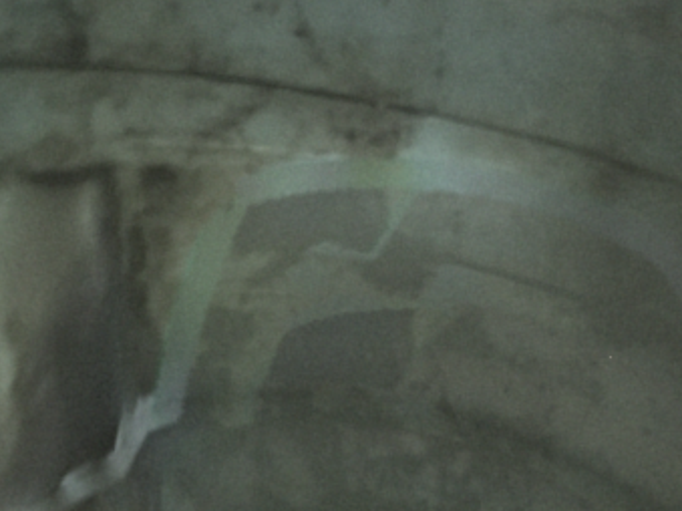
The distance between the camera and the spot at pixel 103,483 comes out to 21 cm.
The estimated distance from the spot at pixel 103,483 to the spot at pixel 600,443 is 19 cm.
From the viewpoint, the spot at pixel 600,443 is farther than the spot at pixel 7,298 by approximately 10 cm.
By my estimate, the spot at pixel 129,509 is 21 cm from the camera.
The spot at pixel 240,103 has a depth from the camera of 22 cm.
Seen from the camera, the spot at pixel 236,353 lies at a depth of 26 cm.
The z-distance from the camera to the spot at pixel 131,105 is 20 cm.
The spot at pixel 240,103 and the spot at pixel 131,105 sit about 4 cm from each other.
